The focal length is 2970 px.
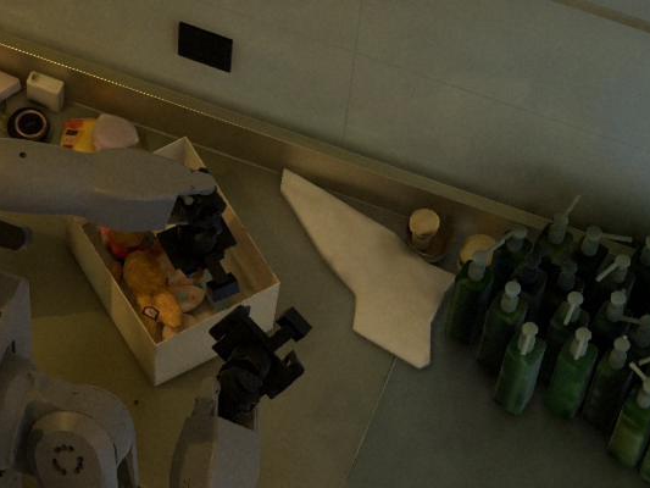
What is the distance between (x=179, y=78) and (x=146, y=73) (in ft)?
0.190

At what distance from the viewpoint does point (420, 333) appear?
14.983 feet

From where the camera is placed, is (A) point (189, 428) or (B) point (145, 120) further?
(B) point (145, 120)

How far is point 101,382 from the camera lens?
451.8 cm

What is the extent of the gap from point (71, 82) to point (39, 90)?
0.170 feet

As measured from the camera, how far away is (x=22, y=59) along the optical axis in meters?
4.681

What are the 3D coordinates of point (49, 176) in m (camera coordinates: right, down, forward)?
(-0.390, -0.096, 4.202)

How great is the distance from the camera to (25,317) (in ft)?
12.603

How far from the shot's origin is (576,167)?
14.587 feet

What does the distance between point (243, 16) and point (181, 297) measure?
0.444 metres

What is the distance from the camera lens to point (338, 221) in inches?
182.49

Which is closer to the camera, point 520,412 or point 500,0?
point 500,0

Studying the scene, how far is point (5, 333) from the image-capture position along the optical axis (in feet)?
12.341

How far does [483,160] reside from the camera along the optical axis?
177.96 inches

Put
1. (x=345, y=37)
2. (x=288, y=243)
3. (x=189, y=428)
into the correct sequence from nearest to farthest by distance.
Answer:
(x=189, y=428), (x=345, y=37), (x=288, y=243)

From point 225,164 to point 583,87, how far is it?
701mm

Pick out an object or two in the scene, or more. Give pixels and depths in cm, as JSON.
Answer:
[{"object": "green pump bottle", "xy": [642, 422], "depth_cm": 436.0}, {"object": "white charger block", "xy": [38, 90], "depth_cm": 469.2}, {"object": "folded beige cloth", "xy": [406, 286], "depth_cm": 459.0}]

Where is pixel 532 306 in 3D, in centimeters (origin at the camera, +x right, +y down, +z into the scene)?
(31.2, 9.5, 446.6)
